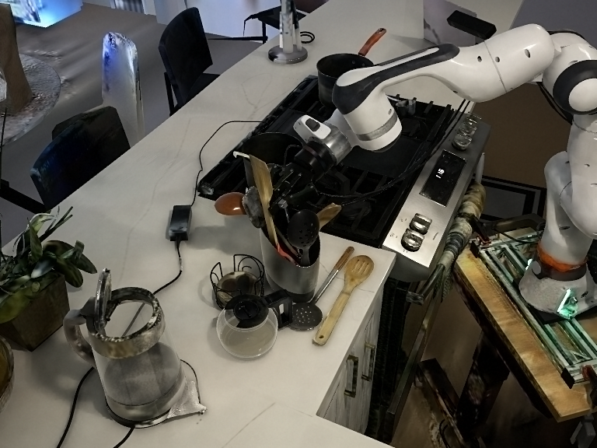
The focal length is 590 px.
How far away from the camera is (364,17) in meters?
2.699

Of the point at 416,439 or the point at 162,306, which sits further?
the point at 416,439

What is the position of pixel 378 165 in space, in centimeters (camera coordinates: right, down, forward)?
(23.5, -17.3, 173.7)

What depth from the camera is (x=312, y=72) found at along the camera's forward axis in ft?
7.445

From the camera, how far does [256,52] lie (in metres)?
2.420

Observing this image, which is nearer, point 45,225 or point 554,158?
point 554,158

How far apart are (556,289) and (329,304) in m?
0.589

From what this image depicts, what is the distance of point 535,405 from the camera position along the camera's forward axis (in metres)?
1.460

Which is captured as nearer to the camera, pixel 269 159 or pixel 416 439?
pixel 269 159

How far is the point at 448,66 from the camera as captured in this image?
1124 mm

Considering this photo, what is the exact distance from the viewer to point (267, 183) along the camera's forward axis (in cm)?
119.1

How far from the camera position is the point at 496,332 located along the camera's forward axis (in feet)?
5.183

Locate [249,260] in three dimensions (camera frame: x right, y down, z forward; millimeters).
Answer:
(-121, 90, 1468)

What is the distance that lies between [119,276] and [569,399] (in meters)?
1.110

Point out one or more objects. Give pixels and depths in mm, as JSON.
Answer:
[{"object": "wooden spatula", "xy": [260, 166], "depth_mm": 1172}, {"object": "transparent container", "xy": [117, 348], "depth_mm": 984}, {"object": "green potted plant", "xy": [29, 320], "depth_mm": 1208}, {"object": "glass pot", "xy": [249, 322], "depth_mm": 1182}, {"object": "black power adapter", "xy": [179, 218], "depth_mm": 1547}]

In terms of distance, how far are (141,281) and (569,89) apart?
1014mm

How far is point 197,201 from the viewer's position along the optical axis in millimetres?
1656

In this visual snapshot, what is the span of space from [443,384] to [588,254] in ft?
2.484
